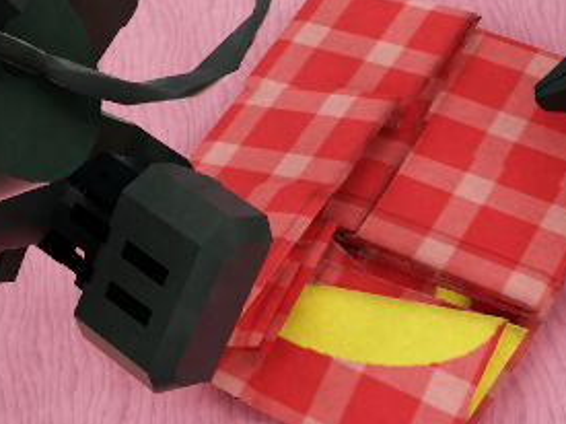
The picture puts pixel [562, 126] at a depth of 65.3 cm.
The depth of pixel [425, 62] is 66.9 cm.
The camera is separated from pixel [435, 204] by 62.8 cm.
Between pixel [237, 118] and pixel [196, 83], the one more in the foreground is pixel [196, 83].
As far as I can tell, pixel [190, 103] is 69.6 cm from the camera.
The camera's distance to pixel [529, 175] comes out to 63.7 cm.
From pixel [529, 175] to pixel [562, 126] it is 3.2 cm.
